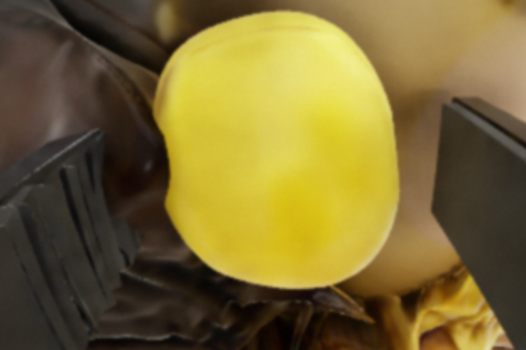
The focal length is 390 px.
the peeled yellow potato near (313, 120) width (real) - 4.2 centimeters
